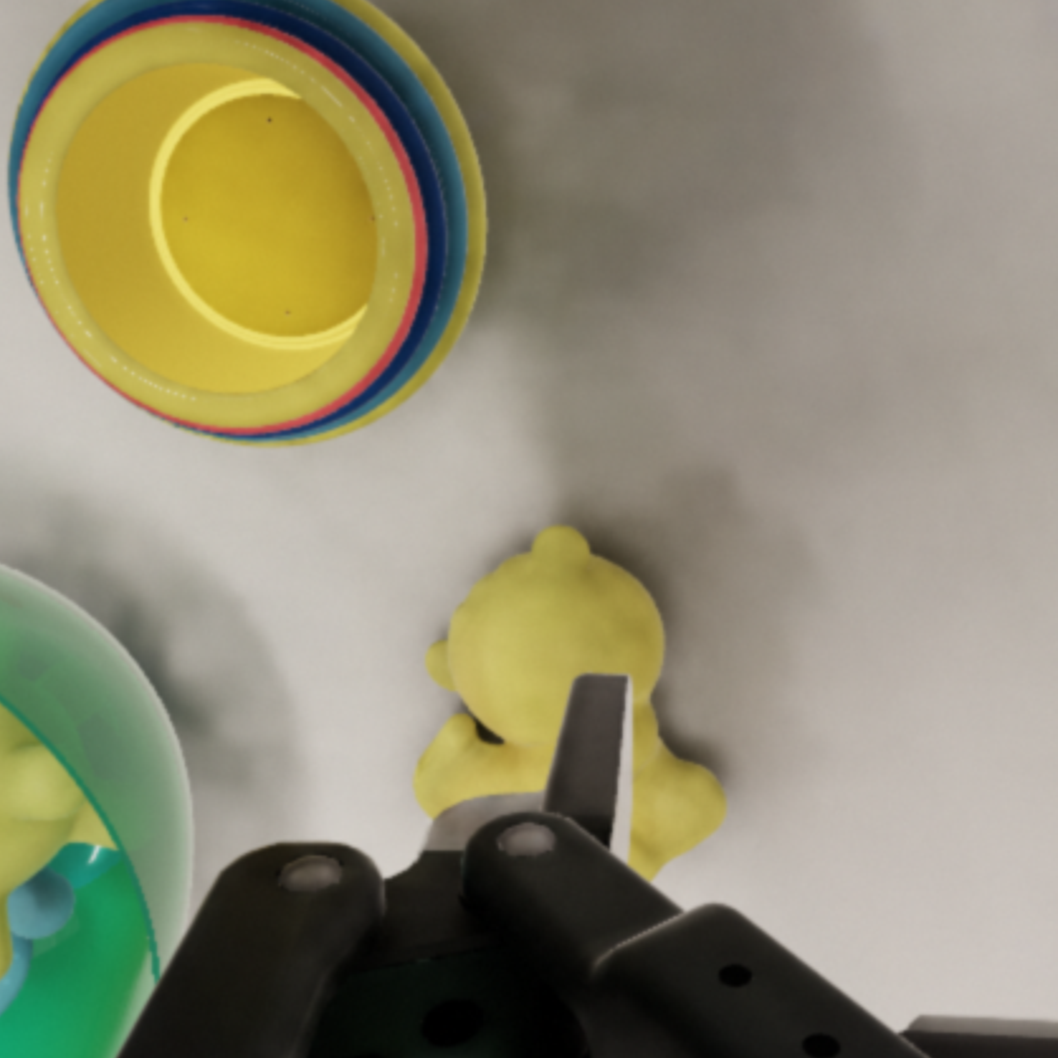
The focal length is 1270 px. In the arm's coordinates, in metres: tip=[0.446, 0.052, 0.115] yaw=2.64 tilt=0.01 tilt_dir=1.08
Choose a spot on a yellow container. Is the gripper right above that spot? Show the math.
Yellow container: at (150, 327)
Spot straight below the gripper: (827, 465)
Error right in the image ~ -0.130 m
Error up in the image ~ 0.038 m
Image right, in the arm's axes = (cos(yaw), sin(yaw)) = (cos(2.64), sin(2.64)) = (-0.877, 0.481)
Image up, in the arm's axes = (-sin(yaw), cos(yaw)) = (-0.481, -0.877)
Move = error right * image right + error up * image up = -0.130 * (-0.877, 0.481) + 0.038 * (-0.481, -0.877) = (0.096, -0.096) m
Goal = tip + move = (0.446, 0.052) + (0.096, -0.096) = (0.542, -0.044) m
Length of the move = sqrt(0.096**2 + (-0.096)**2) = 0.136 m
Lined up (within 0.02 m)? 0.136 >= 0.02, so no
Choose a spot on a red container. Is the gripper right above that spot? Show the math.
Red container: at (213, 18)
Spot straight below the gripper: (827, 465)
Error right in the image ~ -0.108 m
Error up in the image ~ 0.089 m
Image right, in the arm's axes = (cos(yaw), sin(yaw)) = (cos(2.64), sin(2.64)) = (-0.877, 0.481)
Image up, in the arm's axes = (-sin(yaw), cos(yaw)) = (-0.481, -0.877)
Move = error right * image right + error up * image up = -0.108 * (-0.877, 0.481) + 0.089 * (-0.481, -0.877) = (0.052, -0.130) m
Goal = tip + move = (0.446, 0.052) + (0.052, -0.130) = (0.498, -0.078) m
Length of the move = sqrt(0.052**2 + (-0.130)**2) = 0.140 m
Lined up (within 0.02 m)? 0.140 >= 0.02, so no
